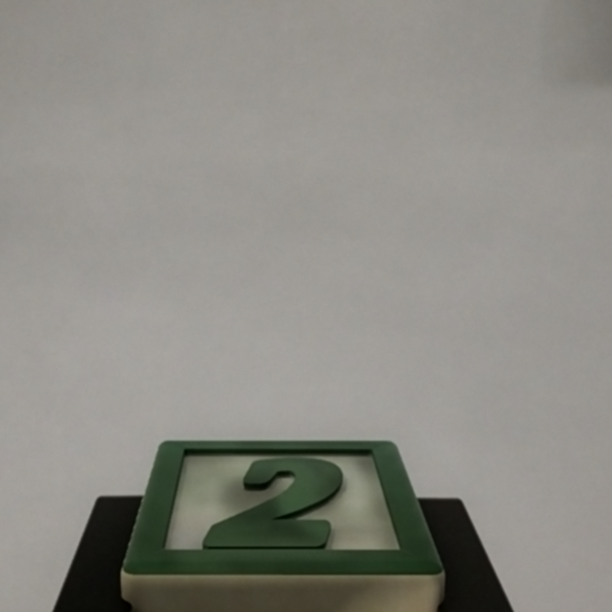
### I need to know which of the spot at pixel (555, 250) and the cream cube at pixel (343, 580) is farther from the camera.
The spot at pixel (555, 250).

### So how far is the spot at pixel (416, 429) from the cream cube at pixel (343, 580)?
10.2 centimetres.

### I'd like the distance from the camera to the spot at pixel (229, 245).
16.6 centimetres.

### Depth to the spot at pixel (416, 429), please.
17.8 centimetres.

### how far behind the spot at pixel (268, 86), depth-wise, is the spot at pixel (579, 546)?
3.0 centimetres.

